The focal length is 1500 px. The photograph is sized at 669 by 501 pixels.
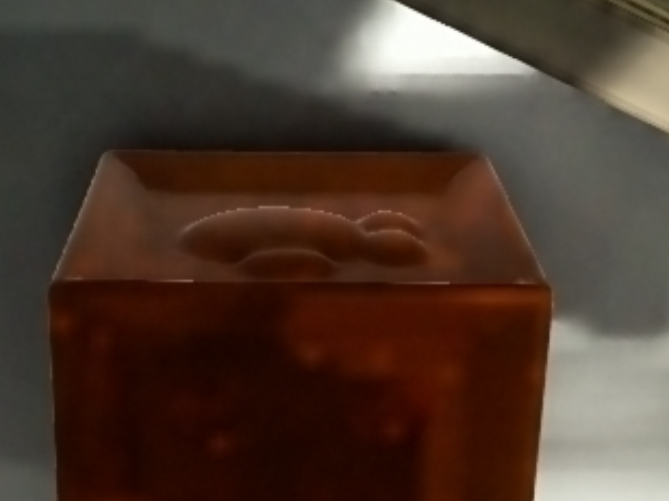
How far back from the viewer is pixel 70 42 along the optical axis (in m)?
0.202

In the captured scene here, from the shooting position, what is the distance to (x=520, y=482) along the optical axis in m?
0.166

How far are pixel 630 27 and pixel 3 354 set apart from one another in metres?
0.108

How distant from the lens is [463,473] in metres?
0.169

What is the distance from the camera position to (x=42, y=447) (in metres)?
0.222

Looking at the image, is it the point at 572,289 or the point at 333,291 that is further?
the point at 572,289

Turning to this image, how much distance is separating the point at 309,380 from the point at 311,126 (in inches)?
2.09

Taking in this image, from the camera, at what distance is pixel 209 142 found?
0.207 metres

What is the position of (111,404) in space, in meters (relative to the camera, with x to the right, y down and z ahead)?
(-0.024, 0.017, 0.163)

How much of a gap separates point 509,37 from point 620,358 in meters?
0.083

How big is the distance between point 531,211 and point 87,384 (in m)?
0.078

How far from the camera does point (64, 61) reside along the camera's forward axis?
0.202 meters

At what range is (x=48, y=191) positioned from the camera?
0.684 feet

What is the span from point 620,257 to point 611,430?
1.08 inches

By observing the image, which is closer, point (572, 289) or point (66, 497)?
point (66, 497)

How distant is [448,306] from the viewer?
0.158 meters

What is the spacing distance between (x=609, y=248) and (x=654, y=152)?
0.049 feet

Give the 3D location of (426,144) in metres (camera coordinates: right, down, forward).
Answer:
(0.013, -0.015, 0.209)

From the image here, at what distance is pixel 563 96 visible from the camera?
0.207m

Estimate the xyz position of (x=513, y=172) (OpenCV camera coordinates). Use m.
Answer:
(0.025, -0.011, 0.211)
